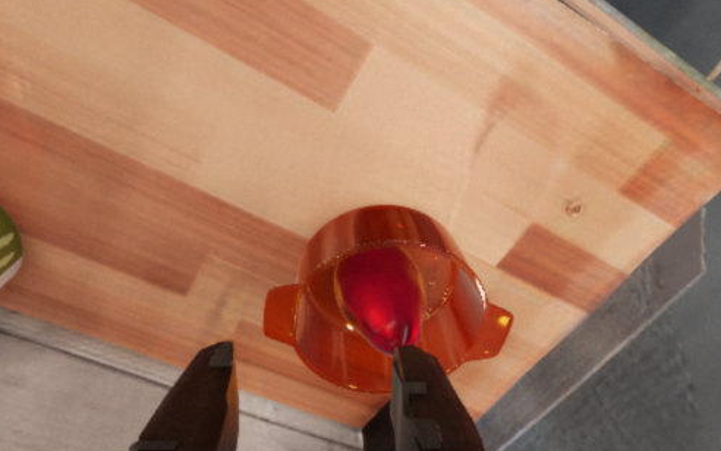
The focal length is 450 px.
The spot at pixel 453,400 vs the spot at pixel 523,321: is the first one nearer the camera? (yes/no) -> Yes.
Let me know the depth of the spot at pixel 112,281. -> It's 21.5 centimeters away.
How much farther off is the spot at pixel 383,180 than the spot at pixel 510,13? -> My estimate is 3.1 centimeters.
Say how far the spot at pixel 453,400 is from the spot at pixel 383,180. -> 10.4 centimeters or so.
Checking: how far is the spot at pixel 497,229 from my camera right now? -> That's 21.6 centimeters.
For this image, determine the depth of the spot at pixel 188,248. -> It's roughly 20.9 centimeters from the lens.
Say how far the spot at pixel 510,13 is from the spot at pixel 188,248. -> About 16.8 centimeters.
